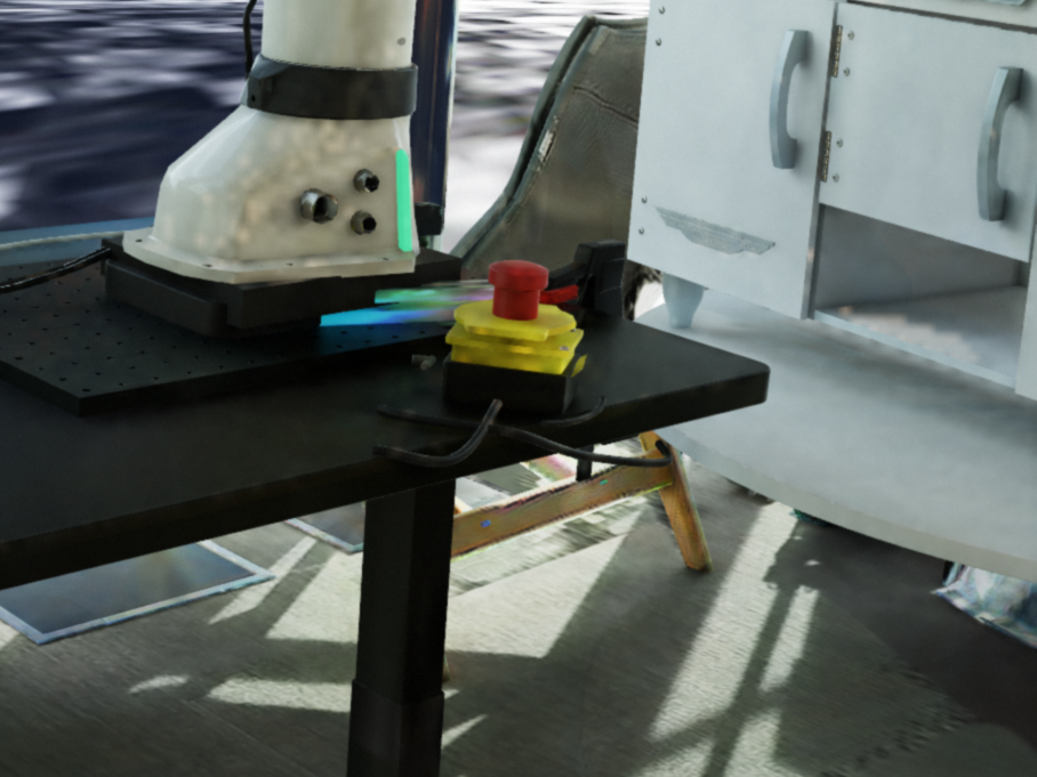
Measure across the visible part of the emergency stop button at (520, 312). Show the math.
True size ≈ 9.6 cm
Edges: (508, 408), (527, 261)
Size in pixels = √((527 - 508)² + (408 - 261)²) = 148 px
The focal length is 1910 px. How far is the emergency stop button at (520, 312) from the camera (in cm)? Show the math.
Depth = focal length · true size / size in pixels = 1910 · 9.6 / 148 = 123.9 cm
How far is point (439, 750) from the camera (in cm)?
158.3
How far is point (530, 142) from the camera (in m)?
2.639
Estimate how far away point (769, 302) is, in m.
1.783
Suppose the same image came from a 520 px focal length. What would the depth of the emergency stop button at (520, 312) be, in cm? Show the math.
Depth = focal length · true size / size in pixels = 520 · 9.6 / 148 = 33.7 cm
